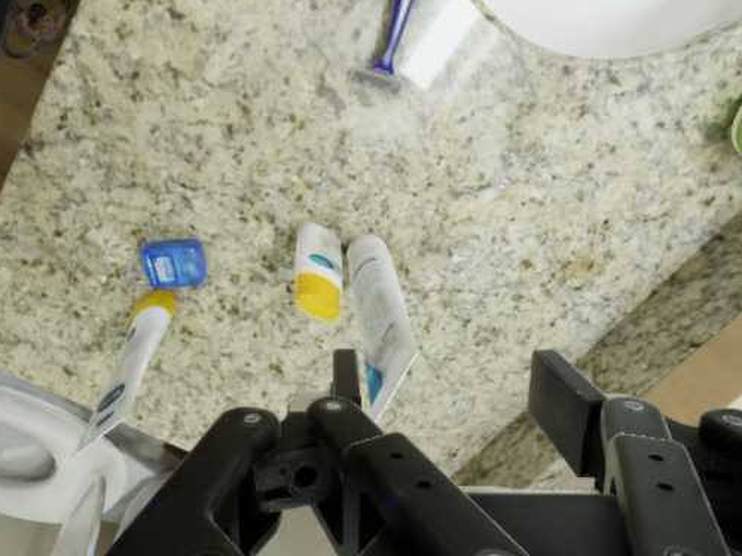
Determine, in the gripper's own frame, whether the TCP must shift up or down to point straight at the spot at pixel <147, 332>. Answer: down
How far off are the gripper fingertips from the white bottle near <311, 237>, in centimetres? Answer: 27.4
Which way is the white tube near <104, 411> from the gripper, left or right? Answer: left
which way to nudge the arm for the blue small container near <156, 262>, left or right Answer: left
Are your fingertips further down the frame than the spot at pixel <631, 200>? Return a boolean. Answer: True
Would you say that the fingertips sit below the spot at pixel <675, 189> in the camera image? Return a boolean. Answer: True
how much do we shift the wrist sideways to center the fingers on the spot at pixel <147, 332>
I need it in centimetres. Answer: left by 18.8
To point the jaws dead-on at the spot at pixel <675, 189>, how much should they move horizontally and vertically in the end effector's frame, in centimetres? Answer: right by 26.5, up by 3.7
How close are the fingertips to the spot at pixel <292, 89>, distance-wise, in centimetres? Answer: 30.3
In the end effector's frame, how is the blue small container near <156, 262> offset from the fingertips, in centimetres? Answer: left by 19.0, down by 2.5, forward by 28.5
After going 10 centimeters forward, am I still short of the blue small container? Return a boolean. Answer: True
